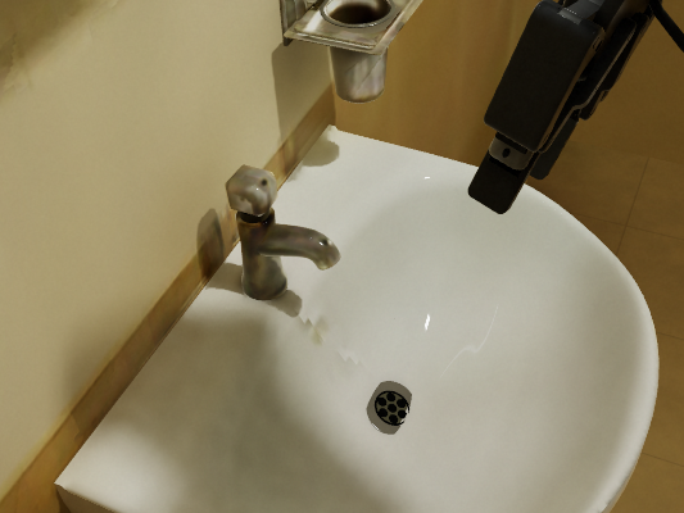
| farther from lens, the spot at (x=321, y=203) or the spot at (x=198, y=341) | the spot at (x=321, y=203) |
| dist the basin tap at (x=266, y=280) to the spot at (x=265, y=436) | 13.7 centimeters |
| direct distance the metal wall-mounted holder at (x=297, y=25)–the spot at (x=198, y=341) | 29.4 centimeters |
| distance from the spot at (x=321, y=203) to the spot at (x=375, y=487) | 28.3 centimeters |
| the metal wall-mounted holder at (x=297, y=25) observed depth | 79.3 centimeters |
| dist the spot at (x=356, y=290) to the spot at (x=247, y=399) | 18.8 centimeters |
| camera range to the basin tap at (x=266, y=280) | 78.7 centimeters |
